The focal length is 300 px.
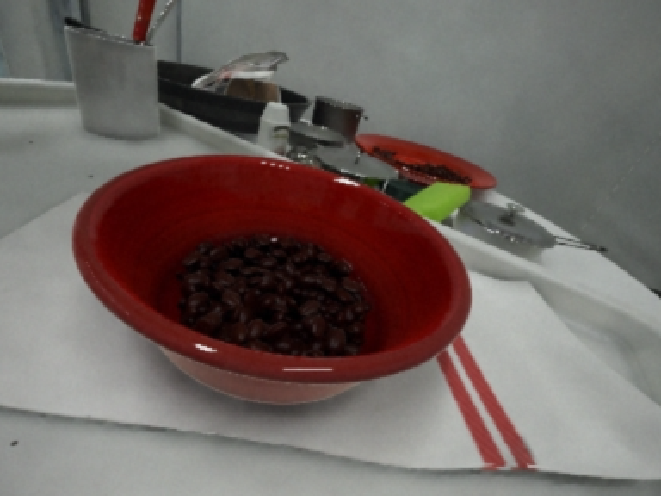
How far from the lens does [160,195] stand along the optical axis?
5.85 inches

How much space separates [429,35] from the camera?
688 mm

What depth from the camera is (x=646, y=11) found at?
59.6 cm

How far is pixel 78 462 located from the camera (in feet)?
0.298

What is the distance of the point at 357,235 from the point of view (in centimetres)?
20.0

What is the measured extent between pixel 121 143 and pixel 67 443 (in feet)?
1.033

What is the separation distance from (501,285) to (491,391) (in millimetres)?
109

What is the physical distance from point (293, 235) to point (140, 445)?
142 millimetres

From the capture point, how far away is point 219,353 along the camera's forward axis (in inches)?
2.72

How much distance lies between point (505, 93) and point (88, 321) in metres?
0.848

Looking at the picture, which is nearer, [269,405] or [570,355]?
[269,405]

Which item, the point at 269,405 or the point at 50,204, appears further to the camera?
the point at 50,204

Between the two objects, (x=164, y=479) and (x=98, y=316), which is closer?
(x=164, y=479)

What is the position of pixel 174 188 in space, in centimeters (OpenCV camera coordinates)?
(-8.5, -3.2, 15.7)

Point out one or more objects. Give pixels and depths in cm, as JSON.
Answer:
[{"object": "white mug", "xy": [100, 57], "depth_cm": 27.6}, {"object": "red bowl", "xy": [117, 247], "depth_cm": 11.1}]

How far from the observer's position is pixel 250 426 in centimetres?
11.1

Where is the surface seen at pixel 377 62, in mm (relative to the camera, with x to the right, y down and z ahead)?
(109, -447, 736)

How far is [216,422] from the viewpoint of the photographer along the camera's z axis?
0.355ft
